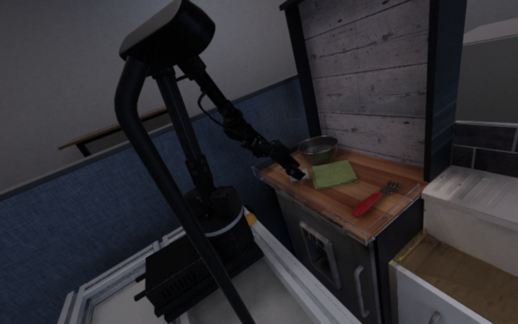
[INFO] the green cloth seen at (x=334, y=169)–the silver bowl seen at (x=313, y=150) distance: 14.9 cm
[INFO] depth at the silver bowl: 70.1 cm
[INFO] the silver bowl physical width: 11.7 cm
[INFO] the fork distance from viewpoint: 41.9 cm
